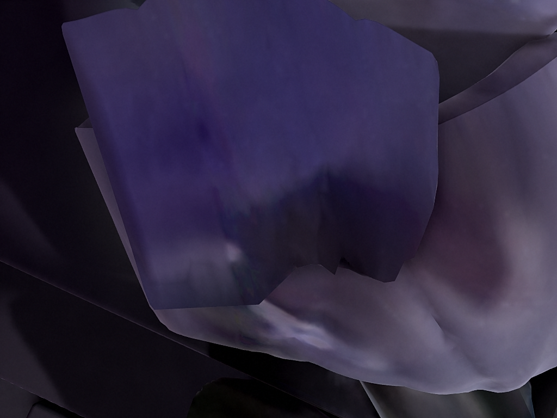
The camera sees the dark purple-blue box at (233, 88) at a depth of 7.4 inches.
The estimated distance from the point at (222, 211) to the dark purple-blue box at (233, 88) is 1.7 inches.
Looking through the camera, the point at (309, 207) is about 7.8 inches away.
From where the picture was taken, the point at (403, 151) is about 7.4 inches away.
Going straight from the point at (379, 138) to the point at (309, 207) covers 1.3 inches.
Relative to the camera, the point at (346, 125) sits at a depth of 7.4 inches.
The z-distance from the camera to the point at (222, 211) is 7.8 inches.
